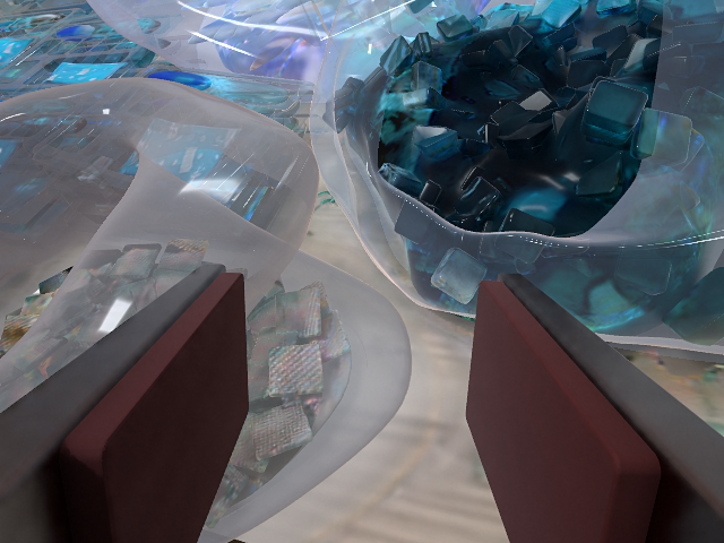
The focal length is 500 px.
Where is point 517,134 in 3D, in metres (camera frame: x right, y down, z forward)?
(0.064, -0.056, 0.203)

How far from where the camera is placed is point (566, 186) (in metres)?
0.180

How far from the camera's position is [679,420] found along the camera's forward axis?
0.121ft

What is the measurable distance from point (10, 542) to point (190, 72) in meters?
0.336

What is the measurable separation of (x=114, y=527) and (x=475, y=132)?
0.216 m

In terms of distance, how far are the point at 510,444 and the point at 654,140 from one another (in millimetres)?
142

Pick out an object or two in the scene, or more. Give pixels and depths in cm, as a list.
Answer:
- clear tray [32, 34]: 46.9 cm

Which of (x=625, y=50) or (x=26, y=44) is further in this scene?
(x=26, y=44)

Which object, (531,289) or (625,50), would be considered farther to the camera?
(625,50)

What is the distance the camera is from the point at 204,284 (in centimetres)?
6.4

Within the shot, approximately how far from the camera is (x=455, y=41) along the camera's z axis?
269 millimetres

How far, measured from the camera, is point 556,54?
26.4 cm

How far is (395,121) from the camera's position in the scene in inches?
9.29

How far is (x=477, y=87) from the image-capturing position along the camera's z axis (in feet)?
0.814

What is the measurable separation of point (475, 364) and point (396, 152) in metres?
0.167

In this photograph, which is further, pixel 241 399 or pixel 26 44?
pixel 26 44

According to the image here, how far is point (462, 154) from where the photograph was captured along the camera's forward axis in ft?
0.701

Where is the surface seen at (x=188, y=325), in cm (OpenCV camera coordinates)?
(-1.9, 0.6, 5.3)
